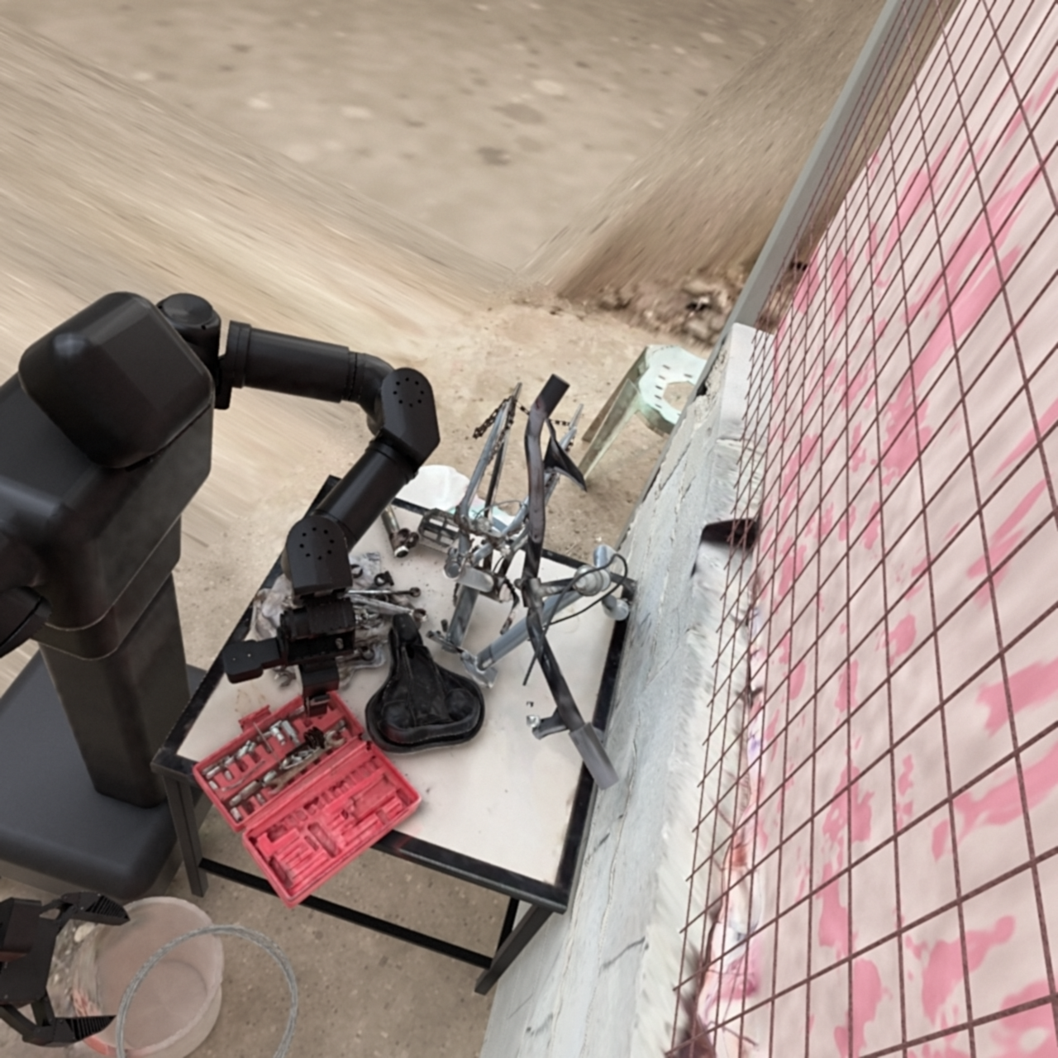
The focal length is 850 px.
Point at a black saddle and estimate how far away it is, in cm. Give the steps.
Location: (445, 709)
Endpoints: (386, 679), (485, 708)
Size in the image = √((485 − 386)² + (708 − 679)²) = 103 px
Real size ≈ 17.3 cm
Depth = focal length × real size ÷ size in the image = 850 × 17.3 ÷ 103 = 142.8 cm
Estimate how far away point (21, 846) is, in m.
1.529
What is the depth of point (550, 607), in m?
1.337
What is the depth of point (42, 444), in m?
0.918
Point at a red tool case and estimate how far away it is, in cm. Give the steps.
Location: (340, 806)
Endpoints: (246, 716), (357, 856)
Size in the image = √((357 − 246)² + (856 − 716)²) = 179 px
Real size ≈ 28.5 cm
Depth = focal length × real size ÷ size in the image = 850 × 28.5 ÷ 179 = 135.3 cm
